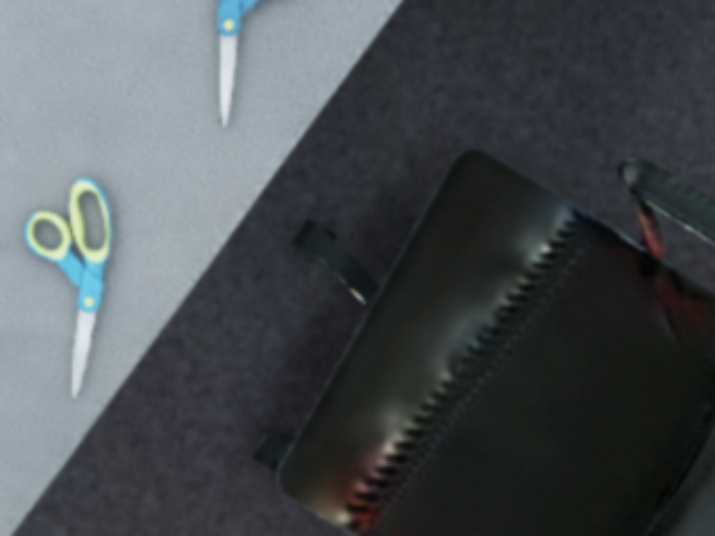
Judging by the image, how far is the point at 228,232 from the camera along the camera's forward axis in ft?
3.082

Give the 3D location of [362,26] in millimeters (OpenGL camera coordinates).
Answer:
(2, 230, -960)

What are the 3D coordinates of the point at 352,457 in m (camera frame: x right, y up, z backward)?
(-0.006, -0.236, -1.217)

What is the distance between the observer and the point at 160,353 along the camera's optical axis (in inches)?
64.35

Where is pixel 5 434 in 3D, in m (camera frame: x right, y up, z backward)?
(-0.338, -0.160, -0.904)

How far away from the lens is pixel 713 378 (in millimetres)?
1312

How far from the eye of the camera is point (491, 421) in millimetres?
1247

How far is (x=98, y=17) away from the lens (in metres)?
0.918

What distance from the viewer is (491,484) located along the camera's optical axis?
124.8 cm

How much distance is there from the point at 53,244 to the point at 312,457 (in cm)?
45.9

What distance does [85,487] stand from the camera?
1614 millimetres

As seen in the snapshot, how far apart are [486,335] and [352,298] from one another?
0.475 metres

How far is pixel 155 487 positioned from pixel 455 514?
61.4cm

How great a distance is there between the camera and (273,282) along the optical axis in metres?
1.667

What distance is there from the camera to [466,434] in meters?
1.241
